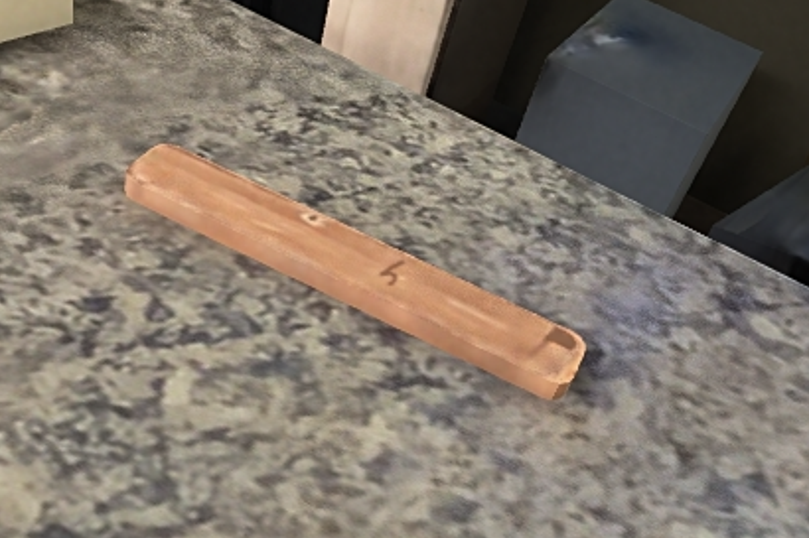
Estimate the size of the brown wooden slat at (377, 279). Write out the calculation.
Real size ≈ 12.5 cm
Edge pixels: (130, 163), (575, 373)
Size in the image = √((575 − 130)² + (373 − 163)²) = 492 px
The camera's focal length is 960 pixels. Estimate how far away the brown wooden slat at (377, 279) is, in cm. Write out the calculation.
Distance from the camera = focal length × real size / size in the image = 960 × 12.5 / 492 = 24.4 cm
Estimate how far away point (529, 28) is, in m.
2.137
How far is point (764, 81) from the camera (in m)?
1.968
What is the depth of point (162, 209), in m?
0.246
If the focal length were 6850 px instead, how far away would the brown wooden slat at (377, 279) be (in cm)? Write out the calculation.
Distance from the camera = focal length × real size / size in the image = 6850 × 12.5 / 492 = 174.0 cm
